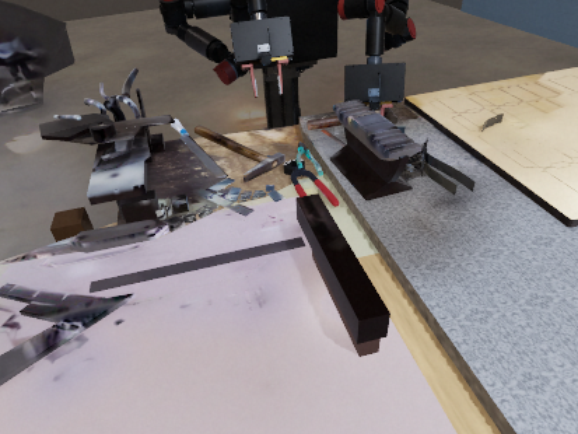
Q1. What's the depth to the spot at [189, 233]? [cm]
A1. 85.6 centimetres

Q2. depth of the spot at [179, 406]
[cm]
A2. 55.9 centimetres

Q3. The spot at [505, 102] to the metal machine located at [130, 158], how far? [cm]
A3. 99.6 centimetres

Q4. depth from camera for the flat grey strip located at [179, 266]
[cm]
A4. 77.4 centimetres

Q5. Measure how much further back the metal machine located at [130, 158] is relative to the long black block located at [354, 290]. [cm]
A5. 33.3 centimetres

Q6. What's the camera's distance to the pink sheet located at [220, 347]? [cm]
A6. 63.1 centimetres

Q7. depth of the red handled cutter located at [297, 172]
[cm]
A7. 99.8 centimetres

